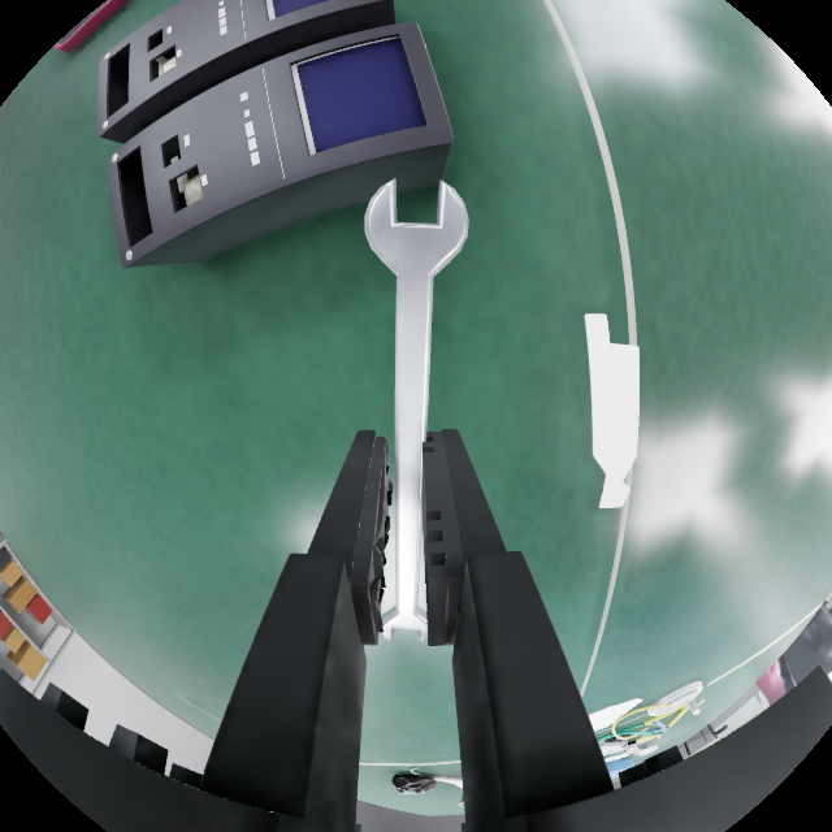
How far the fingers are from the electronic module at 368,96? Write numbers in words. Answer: nine centimetres
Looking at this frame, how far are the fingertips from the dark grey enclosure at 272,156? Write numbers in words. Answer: eight centimetres
